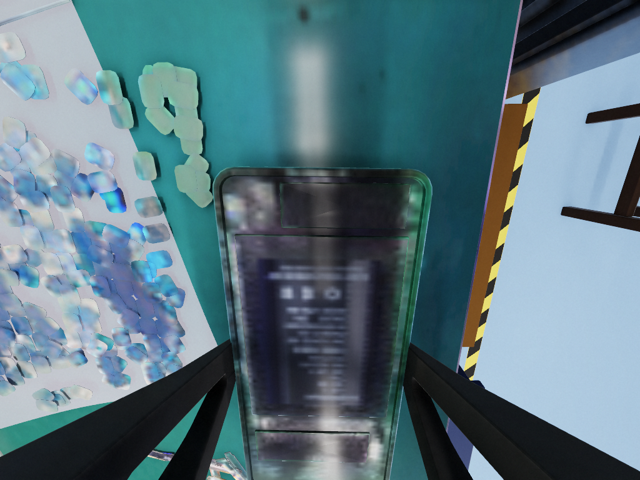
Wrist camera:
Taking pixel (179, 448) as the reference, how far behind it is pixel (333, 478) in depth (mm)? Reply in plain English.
Relative to pixel (179, 448), pixel (333, 478) is further back by 45 mm.

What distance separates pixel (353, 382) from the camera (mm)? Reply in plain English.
Pixel (353, 382) appears at a camera distance of 103 mm.

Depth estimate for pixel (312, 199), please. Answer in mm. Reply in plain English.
From the lens, pixel (312, 199) is about 80 mm away.

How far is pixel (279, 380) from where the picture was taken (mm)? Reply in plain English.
Pixel (279, 380) lies at roughly 103 mm from the camera.

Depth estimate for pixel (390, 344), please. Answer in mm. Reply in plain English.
The camera is separated from pixel (390, 344) by 97 mm.

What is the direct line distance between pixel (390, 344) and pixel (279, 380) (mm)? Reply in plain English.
distance from pixel (390, 344) to pixel (279, 380) is roughly 50 mm

